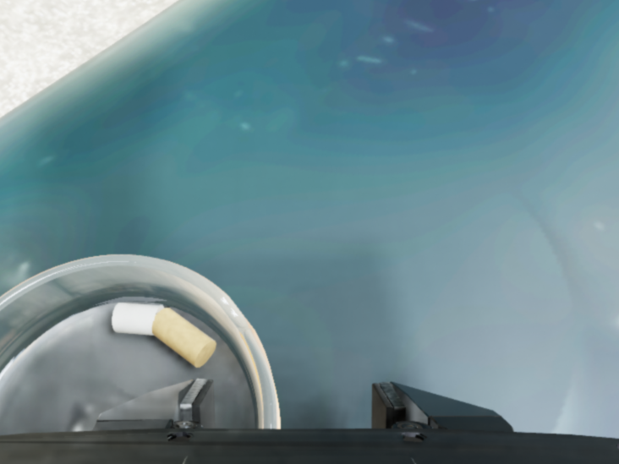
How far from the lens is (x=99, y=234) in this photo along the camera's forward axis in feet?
0.716

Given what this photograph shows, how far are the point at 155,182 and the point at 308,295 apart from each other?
0.267ft

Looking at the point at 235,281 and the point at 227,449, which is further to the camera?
the point at 235,281

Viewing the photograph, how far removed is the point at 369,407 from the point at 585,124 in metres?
0.142

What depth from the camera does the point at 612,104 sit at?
0.233 metres

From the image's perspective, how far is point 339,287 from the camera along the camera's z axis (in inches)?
7.88

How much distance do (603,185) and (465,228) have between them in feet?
0.177

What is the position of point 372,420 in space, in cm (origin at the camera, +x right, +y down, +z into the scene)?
(1.7, 5.2, 15.4)

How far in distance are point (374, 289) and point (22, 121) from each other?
0.581 feet

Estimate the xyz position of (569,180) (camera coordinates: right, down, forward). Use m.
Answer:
(0.097, -0.019, 0.216)

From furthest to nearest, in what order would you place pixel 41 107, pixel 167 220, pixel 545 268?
pixel 41 107
pixel 167 220
pixel 545 268

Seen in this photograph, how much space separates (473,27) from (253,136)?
0.368 ft

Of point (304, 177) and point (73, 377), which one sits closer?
point (73, 377)

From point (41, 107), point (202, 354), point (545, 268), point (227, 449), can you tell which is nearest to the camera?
point (227, 449)

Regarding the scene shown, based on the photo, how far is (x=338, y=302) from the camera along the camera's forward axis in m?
0.197

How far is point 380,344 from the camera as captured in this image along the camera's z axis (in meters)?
0.189

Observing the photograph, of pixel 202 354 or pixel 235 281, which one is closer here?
pixel 202 354

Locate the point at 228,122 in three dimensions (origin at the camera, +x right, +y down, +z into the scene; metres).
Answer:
(-0.035, -0.047, 0.242)

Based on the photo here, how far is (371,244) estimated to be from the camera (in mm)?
208

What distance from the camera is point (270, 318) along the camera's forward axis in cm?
19.6

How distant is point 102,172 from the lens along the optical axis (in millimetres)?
234

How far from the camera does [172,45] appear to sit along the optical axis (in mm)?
269

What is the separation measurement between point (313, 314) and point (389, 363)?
0.101 feet
